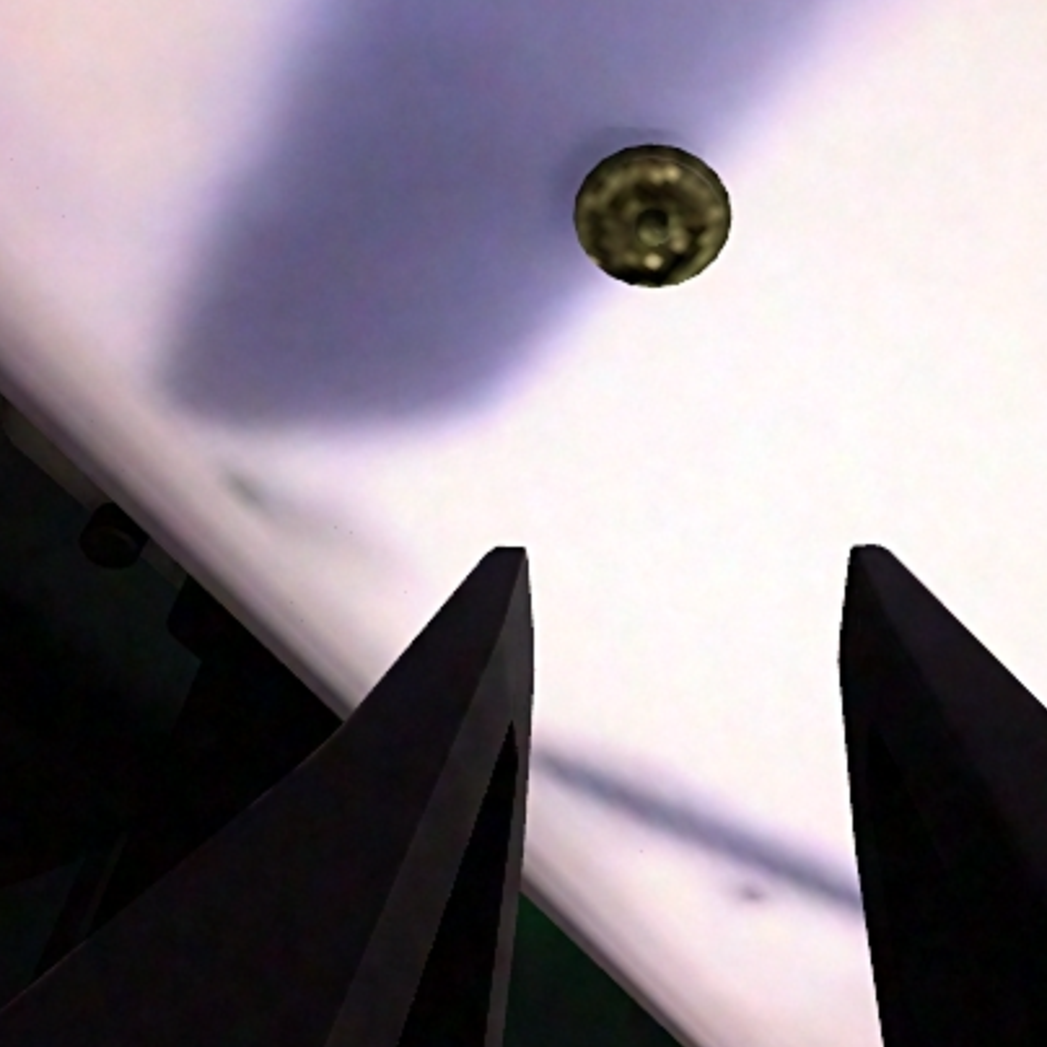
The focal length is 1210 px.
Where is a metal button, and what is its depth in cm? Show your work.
Location: (638, 234)
Opposite edges: (598, 162), (706, 269)
Size in pixels = √((706 − 598)² + (269 − 162)²) = 152 px
Real size ≈ 1.9 cm
Depth = focal length × real size / size in pixels = 1210 × 1.9 / 152 = 15.1 cm
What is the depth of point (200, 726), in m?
0.720
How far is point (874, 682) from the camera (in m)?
0.092
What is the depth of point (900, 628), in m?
0.086
